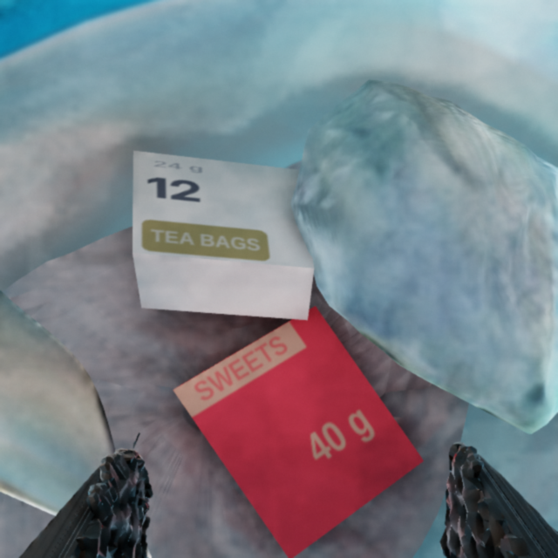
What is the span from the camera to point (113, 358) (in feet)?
0.74

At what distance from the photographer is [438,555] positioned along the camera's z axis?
25.9cm

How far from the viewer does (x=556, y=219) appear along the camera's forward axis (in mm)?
197

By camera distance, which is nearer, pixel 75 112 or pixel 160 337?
pixel 75 112

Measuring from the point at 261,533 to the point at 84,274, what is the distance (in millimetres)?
110

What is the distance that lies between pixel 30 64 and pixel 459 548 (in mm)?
116

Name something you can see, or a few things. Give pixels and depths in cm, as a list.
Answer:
- white printed carton (257, 255): 18.9 cm
- red box (326, 459): 20.1 cm

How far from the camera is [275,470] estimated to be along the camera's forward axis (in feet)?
0.65

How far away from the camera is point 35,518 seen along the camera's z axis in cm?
22.0

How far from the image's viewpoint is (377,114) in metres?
0.20

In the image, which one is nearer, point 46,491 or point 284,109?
point 46,491

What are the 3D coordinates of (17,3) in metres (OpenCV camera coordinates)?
(-0.038, -0.040, 0.094)

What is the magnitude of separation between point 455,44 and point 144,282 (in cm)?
11.0

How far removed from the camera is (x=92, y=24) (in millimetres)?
116

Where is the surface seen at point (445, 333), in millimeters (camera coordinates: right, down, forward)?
(48, 16, 186)

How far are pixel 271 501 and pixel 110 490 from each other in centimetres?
11.6

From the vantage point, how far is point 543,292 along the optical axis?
0.19 m

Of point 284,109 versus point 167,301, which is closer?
point 167,301
